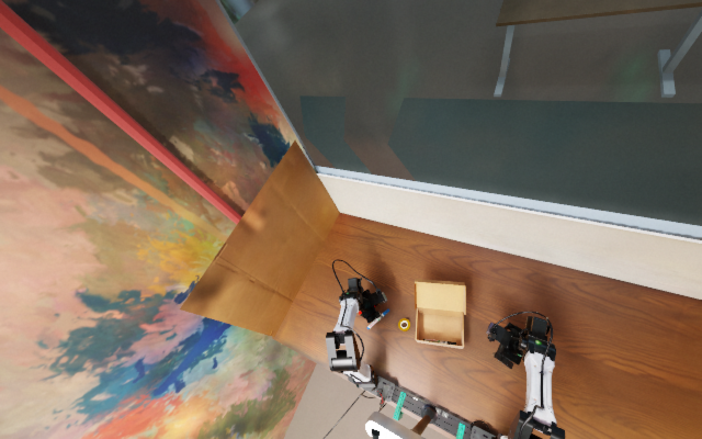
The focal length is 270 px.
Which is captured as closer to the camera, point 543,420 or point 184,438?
point 543,420

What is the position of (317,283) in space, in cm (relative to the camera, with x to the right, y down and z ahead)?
(-18.7, 35.9, 152.8)

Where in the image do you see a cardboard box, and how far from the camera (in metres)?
(450,302), 1.161 metres

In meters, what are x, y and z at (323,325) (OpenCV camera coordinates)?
(-0.143, 0.542, 1.399)

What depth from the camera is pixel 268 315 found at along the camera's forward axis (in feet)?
4.463

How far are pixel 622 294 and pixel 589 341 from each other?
0.247 meters

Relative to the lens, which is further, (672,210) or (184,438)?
(184,438)

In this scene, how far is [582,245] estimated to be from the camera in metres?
1.053

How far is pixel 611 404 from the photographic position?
0.959 metres

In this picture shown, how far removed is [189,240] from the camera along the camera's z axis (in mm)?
947

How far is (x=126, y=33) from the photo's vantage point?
0.681 meters

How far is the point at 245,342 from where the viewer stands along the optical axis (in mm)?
1311

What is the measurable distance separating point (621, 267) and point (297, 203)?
1.381 metres

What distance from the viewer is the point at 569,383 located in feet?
3.340

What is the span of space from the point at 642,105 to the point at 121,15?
124.9 cm

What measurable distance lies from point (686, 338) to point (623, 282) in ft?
0.777

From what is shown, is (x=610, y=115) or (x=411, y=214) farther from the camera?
(x=411, y=214)

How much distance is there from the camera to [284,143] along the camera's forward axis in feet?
4.074
